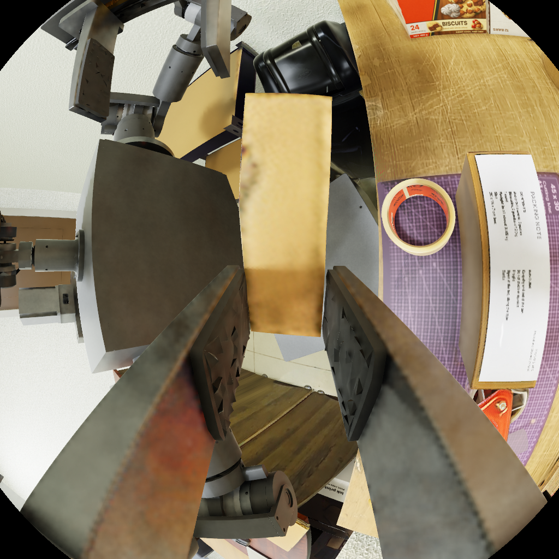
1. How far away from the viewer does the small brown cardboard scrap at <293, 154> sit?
2.3 inches
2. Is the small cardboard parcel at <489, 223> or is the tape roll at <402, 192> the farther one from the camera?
the tape roll
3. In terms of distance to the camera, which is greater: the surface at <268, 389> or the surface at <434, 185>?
the surface at <268, 389>
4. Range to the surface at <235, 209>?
15.5 inches
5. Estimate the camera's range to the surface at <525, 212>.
4.5 inches
